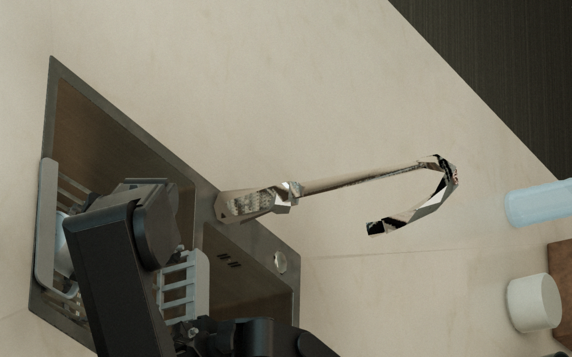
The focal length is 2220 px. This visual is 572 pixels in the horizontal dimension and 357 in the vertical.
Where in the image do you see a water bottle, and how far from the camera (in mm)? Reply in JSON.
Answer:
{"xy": [547, 198], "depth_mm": 4616}

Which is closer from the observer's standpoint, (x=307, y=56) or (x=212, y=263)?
(x=212, y=263)

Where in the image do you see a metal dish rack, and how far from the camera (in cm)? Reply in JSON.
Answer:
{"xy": [44, 279], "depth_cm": 304.0}

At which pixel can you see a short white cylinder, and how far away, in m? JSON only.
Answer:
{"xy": [527, 309], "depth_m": 4.527}

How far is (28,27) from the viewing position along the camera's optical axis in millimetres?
3161

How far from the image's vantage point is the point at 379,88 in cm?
421.5

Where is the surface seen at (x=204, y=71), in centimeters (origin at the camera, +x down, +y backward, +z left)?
(-17.4, -360.4, 13.2)

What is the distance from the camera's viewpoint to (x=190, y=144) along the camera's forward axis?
11.513ft

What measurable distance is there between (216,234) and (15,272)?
0.59m

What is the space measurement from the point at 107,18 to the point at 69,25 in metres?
0.11

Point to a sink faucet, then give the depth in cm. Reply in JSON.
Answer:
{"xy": [277, 199], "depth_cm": 347.8}

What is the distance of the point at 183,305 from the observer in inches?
134.03

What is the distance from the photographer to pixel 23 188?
306.1 centimetres

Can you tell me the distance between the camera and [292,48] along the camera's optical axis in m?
3.91

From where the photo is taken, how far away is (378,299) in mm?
4010

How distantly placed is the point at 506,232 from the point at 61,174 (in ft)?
5.50

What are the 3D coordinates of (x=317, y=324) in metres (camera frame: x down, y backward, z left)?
(0.248, -3.771, -0.053)

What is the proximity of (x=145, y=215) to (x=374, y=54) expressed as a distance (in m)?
1.58

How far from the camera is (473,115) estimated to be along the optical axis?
4617mm

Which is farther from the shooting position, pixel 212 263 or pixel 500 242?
pixel 500 242

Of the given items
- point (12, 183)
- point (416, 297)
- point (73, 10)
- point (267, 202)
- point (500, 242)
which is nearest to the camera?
point (12, 183)
